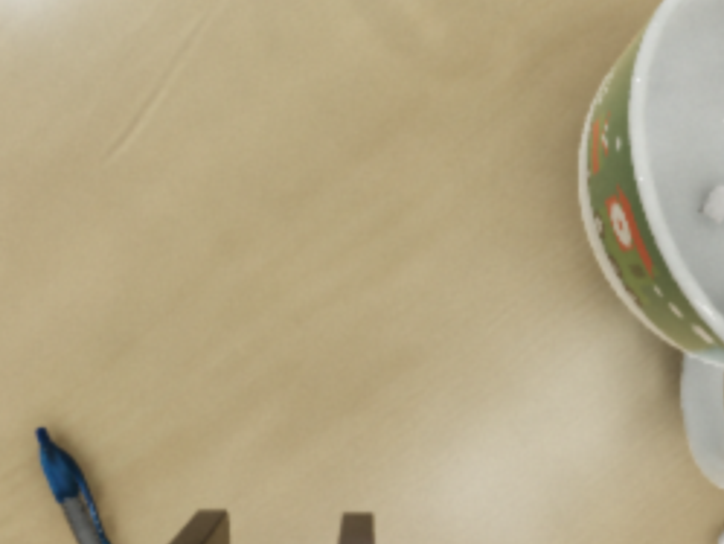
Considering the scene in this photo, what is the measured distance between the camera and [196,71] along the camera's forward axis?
247 mm

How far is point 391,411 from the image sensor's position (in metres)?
0.236

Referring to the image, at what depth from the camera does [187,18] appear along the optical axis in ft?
0.817

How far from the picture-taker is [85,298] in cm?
24.5

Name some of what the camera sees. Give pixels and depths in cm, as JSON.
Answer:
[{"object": "blue pen", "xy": [59, 475], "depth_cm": 23.1}]

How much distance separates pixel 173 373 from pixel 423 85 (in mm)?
138

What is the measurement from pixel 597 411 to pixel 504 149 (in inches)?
3.91

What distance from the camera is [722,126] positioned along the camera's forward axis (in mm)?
227

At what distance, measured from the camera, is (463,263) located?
23.7 centimetres

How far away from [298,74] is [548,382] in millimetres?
143

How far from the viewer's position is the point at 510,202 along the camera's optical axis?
23.8 centimetres

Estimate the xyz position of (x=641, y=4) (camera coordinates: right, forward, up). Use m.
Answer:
(0.107, 0.240, 0.108)

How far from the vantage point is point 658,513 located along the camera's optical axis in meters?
0.228

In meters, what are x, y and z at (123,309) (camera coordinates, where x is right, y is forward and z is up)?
(-0.088, 0.243, -0.012)

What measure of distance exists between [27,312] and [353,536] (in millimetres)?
181
